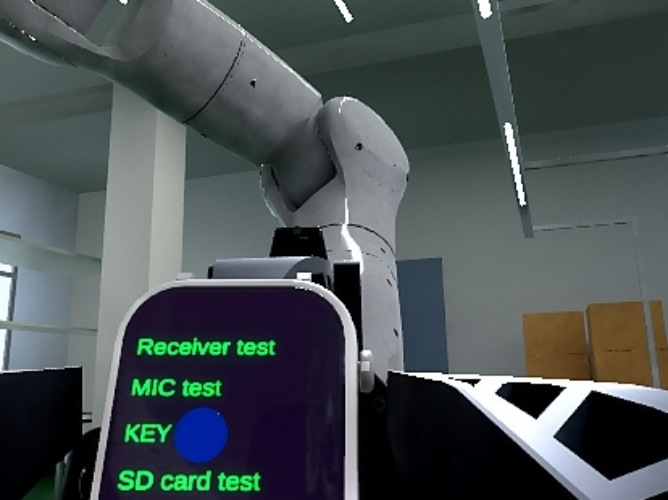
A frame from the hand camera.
The camera is separated from the surface at (526, 495) by 4 centimetres.
From where the picture was taken, the surface at (384, 189) is about 52 centimetres away.
Of the surface at (223, 347) and the surface at (376, 187), the one sitting further away is the surface at (376, 187).
A string stretched from the surface at (223, 347) to the surface at (357, 212) would measure 39 centimetres.
